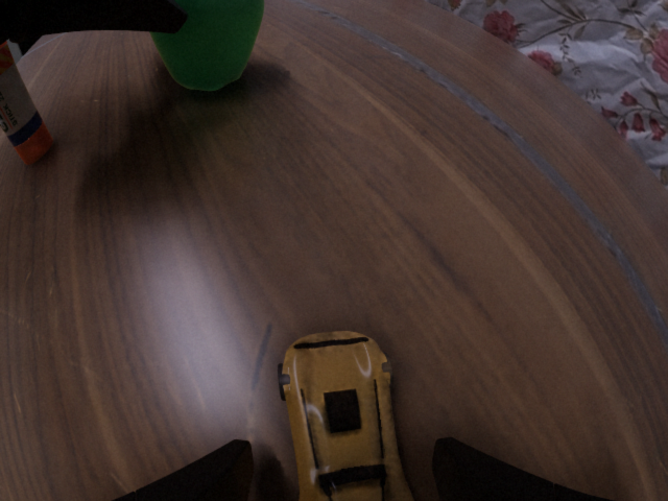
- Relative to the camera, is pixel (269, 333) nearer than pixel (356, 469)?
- no
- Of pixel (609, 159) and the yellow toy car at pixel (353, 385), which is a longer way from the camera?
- pixel (609, 159)
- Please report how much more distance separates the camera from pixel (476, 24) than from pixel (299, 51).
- 15.6 centimeters
